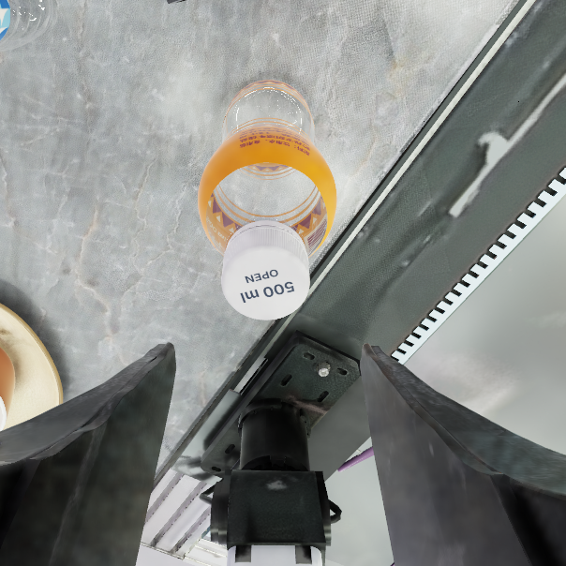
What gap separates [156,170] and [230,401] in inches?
10.21

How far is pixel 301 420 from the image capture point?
1.506 ft

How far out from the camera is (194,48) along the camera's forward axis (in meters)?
0.306

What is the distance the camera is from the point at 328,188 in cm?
19.4

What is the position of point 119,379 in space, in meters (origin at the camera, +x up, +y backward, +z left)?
(-0.022, -0.110, 0.039)

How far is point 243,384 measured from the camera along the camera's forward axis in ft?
1.619

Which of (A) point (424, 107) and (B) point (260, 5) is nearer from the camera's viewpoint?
(B) point (260, 5)

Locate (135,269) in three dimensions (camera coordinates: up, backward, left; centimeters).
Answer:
(1.4, -40.7, 13.3)

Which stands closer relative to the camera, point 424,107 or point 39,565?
point 39,565

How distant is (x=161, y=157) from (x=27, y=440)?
308mm

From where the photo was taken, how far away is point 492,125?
1.138 ft

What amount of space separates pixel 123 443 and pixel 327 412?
0.395 meters

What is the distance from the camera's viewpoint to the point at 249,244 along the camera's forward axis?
14.9 cm

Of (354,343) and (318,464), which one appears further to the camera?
(318,464)

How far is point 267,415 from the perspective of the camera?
44.7cm

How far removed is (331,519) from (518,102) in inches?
13.22

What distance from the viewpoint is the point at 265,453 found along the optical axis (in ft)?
1.360
